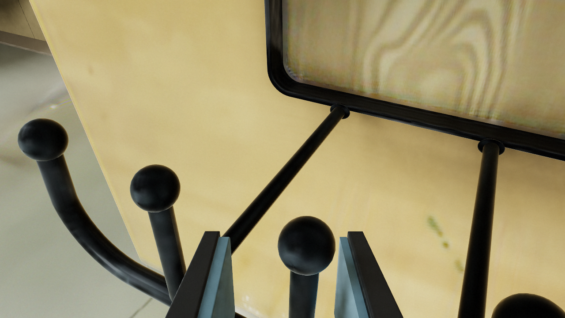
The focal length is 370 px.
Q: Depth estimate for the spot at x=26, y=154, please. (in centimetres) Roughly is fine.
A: 11
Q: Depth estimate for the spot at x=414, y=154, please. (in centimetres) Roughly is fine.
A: 27
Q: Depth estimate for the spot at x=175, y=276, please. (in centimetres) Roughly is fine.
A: 12
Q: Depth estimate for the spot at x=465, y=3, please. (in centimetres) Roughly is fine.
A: 19
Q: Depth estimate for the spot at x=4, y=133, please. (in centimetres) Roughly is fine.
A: 112
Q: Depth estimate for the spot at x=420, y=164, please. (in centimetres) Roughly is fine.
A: 27
